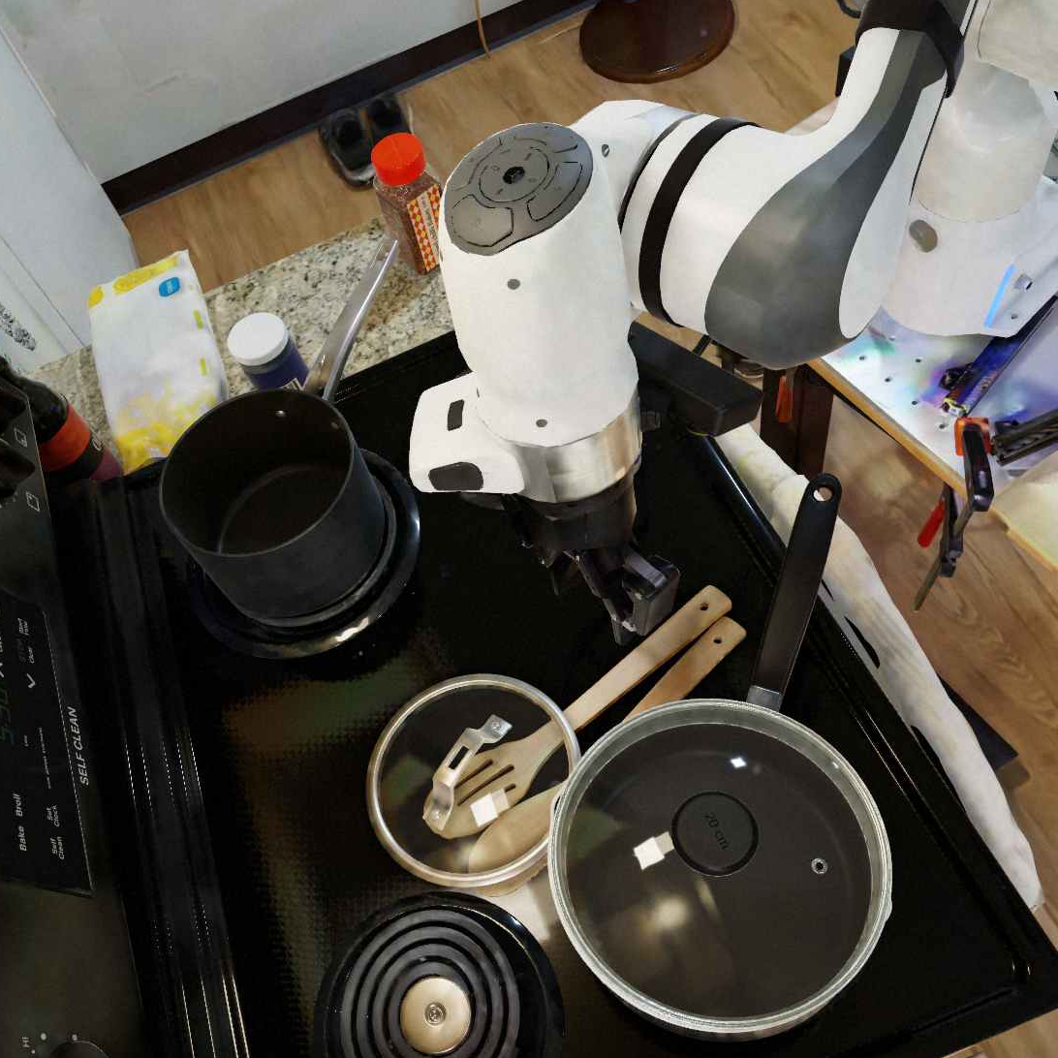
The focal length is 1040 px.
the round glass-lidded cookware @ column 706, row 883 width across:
211 millimeters.
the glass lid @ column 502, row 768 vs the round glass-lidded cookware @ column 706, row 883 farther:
The glass lid.
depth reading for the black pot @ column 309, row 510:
994 millimeters.
